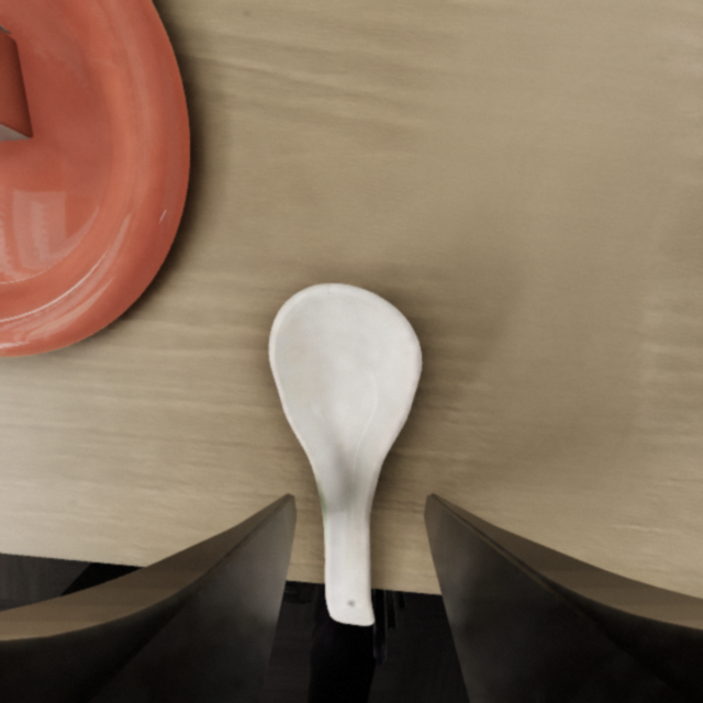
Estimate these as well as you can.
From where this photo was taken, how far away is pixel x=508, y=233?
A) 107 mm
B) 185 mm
A

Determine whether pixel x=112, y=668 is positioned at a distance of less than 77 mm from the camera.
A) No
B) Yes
B

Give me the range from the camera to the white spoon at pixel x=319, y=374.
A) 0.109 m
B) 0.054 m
A

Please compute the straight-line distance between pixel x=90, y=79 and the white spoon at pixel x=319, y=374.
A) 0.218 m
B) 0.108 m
B

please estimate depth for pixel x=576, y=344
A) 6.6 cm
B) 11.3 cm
B

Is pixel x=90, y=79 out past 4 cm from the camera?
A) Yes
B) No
A

